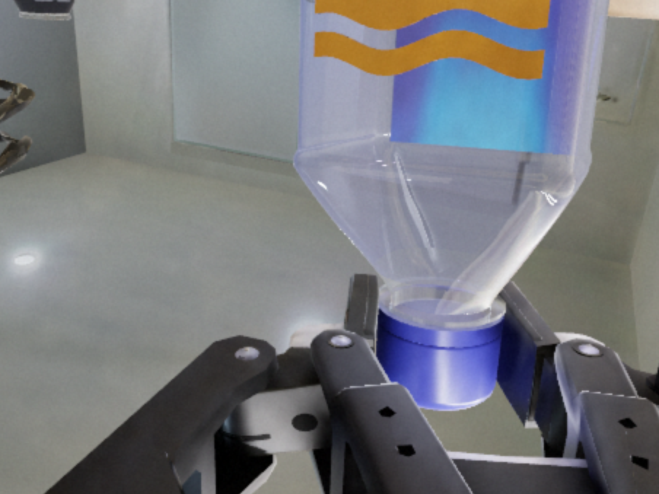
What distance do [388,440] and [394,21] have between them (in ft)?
0.24

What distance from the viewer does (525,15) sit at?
10.1 centimetres

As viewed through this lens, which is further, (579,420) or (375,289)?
(375,289)

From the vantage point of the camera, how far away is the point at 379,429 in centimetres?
8.8

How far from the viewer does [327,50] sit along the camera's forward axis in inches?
4.67

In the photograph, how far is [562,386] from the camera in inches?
4.52

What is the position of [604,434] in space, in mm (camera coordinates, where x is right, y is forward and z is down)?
(41, 91, 28)

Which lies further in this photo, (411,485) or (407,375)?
(407,375)

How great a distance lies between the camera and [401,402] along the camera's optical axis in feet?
0.31

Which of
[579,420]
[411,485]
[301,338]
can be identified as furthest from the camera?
[301,338]

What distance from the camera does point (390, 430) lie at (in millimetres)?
88

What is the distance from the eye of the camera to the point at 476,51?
10.6 centimetres

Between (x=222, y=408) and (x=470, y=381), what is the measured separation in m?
0.07

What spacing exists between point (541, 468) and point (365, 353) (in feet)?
0.12

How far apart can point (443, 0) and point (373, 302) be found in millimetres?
71

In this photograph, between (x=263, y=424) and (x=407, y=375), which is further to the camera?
(x=407, y=375)

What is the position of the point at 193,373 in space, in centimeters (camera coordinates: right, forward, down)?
(-2.5, 10.8, 2.3)

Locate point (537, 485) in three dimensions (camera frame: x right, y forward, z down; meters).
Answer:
(0.031, 0.091, 0.036)

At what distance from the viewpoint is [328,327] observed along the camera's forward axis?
13.9cm

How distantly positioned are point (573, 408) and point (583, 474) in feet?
0.04

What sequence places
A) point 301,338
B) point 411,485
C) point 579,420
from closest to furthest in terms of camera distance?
point 411,485 → point 579,420 → point 301,338

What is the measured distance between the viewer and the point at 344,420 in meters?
0.10

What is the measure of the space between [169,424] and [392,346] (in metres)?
0.07
